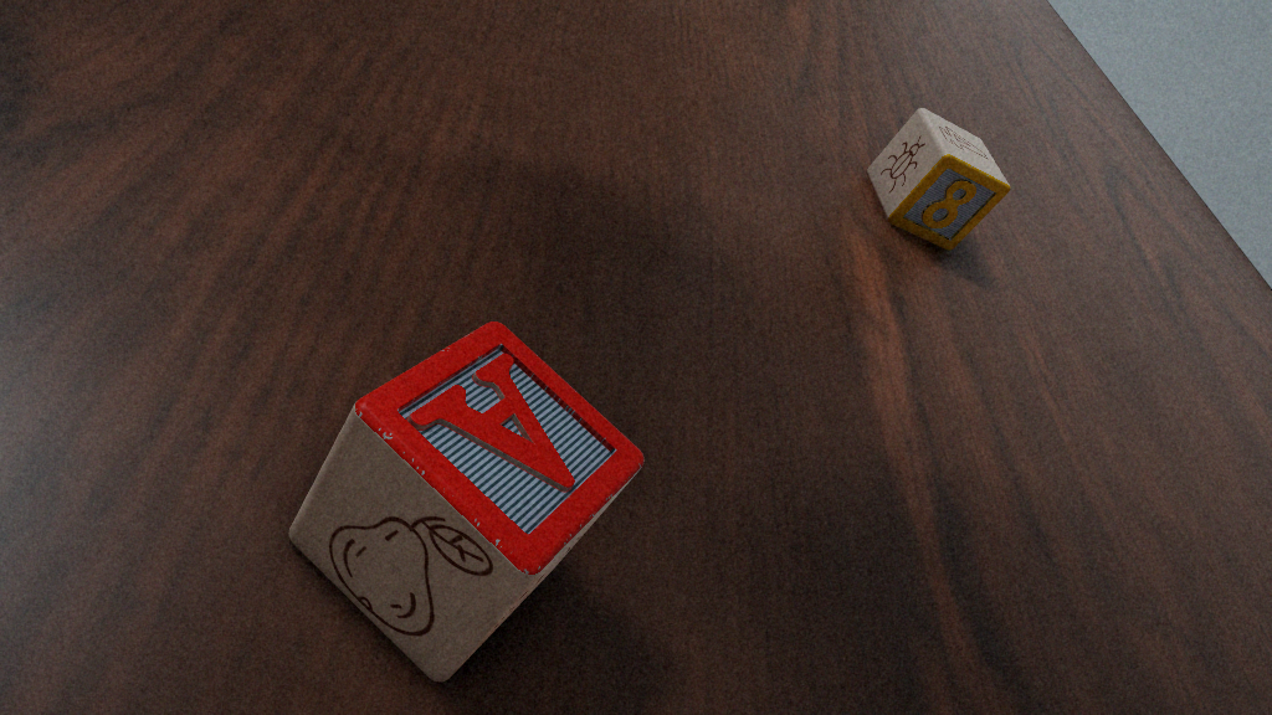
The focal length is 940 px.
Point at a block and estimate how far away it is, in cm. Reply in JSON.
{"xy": [488, 457], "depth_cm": 11.9}
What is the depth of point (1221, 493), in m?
0.314
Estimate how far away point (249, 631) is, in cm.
12.0
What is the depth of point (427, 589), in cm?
11.9
